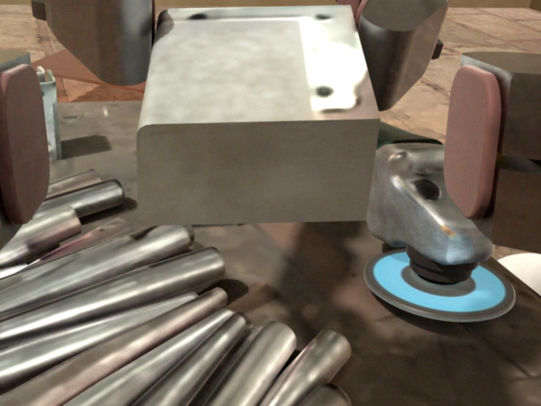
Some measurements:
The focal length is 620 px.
Camera distance of the metal bar at pixel (277, 352)?
328 millimeters
Does the camera see point (9, 259) at a greater distance than point (408, 8)? (Y/N)
Y
Tell me how far into the scene point (342, 221) sits, measured from the camera.
510 millimeters
